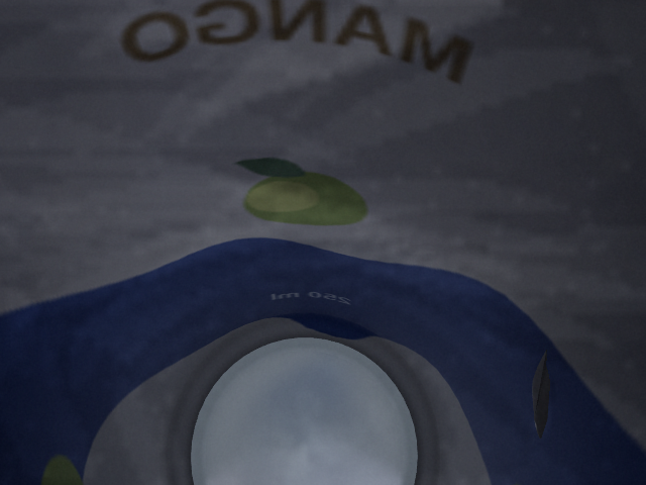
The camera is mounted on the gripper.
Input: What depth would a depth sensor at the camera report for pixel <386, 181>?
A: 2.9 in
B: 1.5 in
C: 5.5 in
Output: A: 2.9 in
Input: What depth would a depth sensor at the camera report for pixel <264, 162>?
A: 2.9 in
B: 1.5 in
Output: A: 2.9 in
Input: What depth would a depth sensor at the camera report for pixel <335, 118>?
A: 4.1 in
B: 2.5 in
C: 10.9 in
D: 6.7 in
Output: B: 2.5 in
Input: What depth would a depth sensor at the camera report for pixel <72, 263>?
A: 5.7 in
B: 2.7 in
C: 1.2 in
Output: B: 2.7 in
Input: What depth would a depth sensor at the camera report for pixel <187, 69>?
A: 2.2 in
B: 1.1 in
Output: A: 2.2 in
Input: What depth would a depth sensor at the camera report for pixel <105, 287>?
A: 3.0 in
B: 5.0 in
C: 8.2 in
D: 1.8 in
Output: A: 3.0 in
